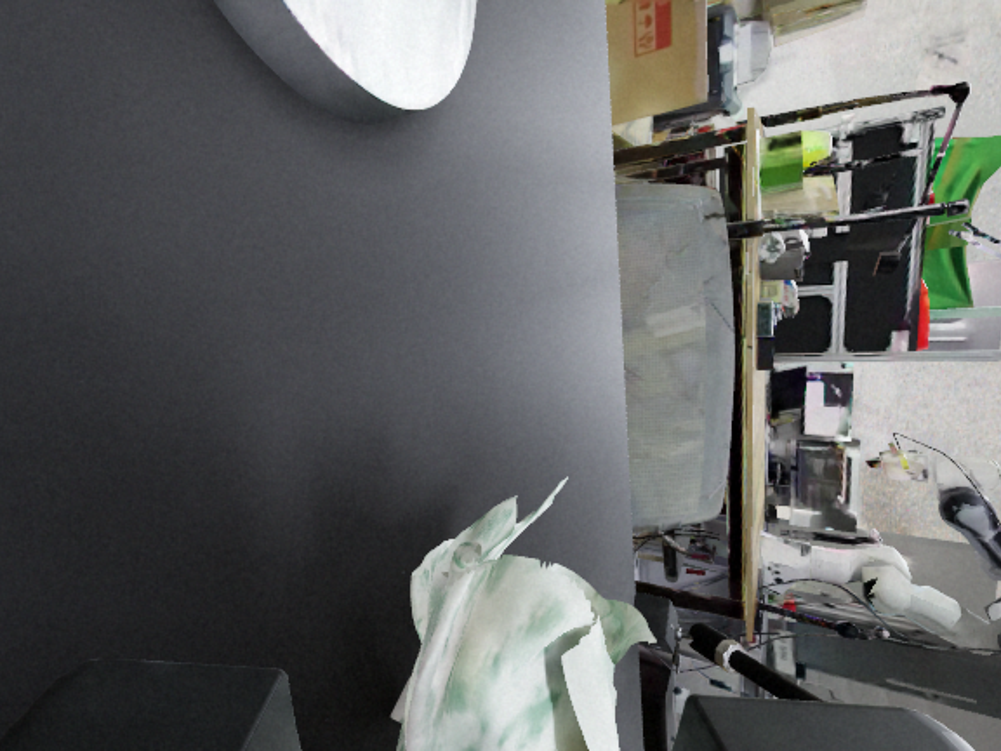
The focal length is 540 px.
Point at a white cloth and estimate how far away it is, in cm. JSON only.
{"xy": [539, 675], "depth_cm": 11.9}
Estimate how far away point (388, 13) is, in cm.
18.9
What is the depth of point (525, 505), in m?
0.35
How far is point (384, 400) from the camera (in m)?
0.23
